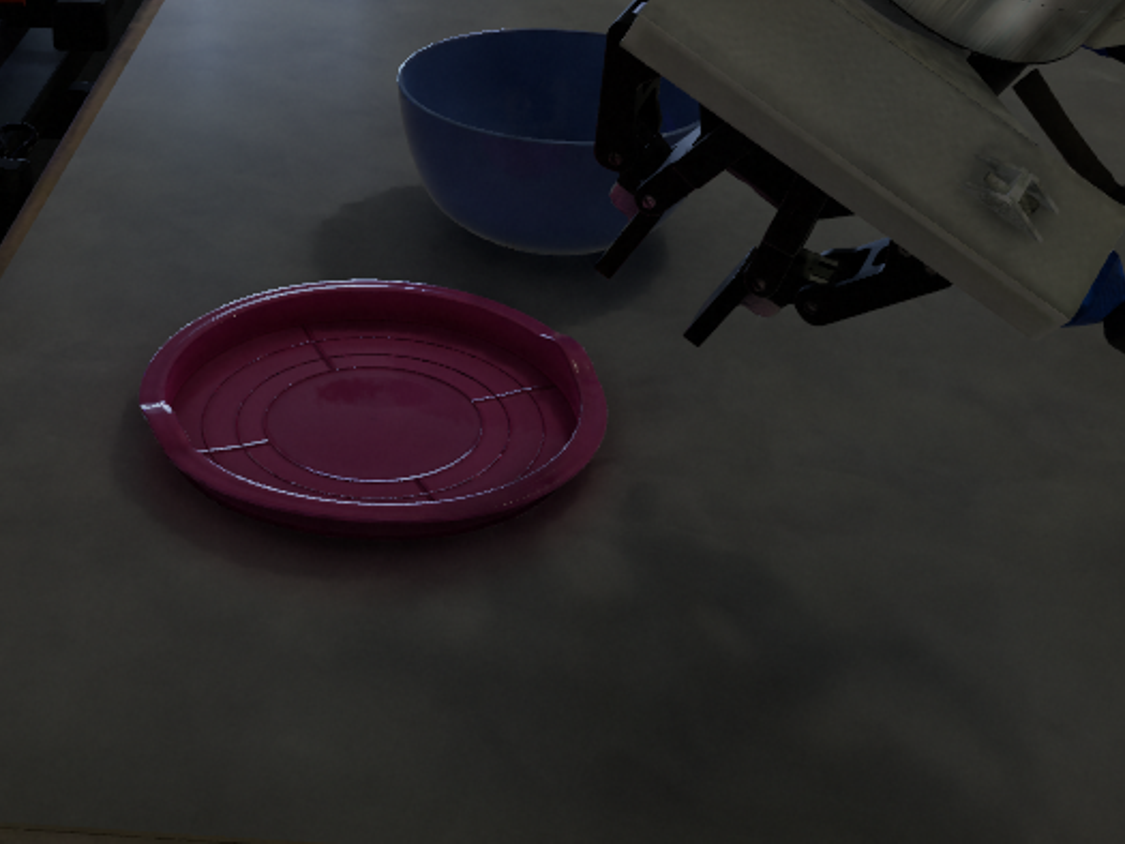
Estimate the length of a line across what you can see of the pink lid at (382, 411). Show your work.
True size ~ 17.2 cm
Opposite edges: (141, 411), (606, 411)
Size in pixels = 606 - 141 = 465 px
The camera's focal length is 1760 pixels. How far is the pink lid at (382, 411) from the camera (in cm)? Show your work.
Depth = focal length * true size / size in pixels = 1760 * 17.2 / 465 = 65.1 cm
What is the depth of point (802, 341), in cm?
73.8
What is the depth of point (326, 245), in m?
0.812
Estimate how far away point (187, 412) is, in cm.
67.2
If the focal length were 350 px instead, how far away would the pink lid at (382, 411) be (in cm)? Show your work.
Depth = focal length * true size / size in pixels = 350 * 17.2 / 465 = 12.9 cm
